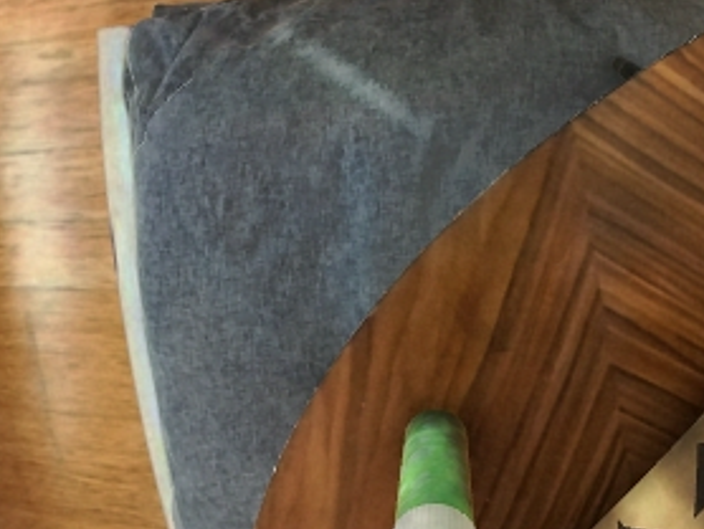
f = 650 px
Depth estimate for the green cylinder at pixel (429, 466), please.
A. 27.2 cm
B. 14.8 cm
B.
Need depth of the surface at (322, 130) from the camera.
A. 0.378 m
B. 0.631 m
B.
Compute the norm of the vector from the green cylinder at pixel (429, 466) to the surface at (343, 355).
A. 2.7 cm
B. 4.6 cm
B.
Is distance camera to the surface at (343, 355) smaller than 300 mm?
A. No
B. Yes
B.
